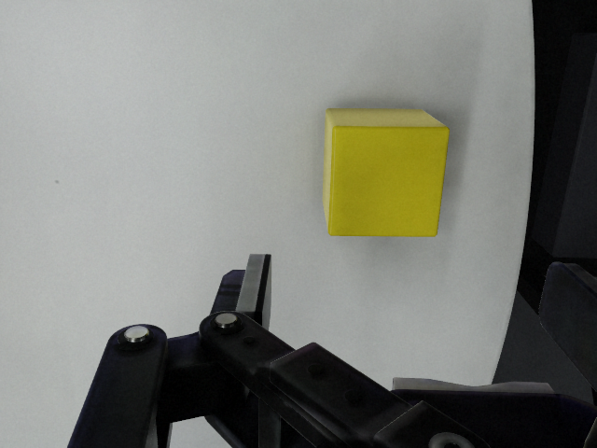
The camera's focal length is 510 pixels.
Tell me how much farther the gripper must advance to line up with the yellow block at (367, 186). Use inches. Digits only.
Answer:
2.1
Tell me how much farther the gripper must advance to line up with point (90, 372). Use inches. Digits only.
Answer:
4.1
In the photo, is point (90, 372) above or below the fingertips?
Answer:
below
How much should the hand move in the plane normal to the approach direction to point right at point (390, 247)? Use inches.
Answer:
0.7 to the right and 1.5 down
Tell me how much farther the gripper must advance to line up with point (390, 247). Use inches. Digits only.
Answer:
4.1
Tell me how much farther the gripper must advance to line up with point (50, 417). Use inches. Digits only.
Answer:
4.1
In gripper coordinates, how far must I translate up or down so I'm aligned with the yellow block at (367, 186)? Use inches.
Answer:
0.5 up
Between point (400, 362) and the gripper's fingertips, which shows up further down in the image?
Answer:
point (400, 362)
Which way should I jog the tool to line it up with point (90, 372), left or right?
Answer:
left
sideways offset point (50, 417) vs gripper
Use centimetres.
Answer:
19.4 to the left
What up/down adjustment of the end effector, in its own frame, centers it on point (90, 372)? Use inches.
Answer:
4.9 down
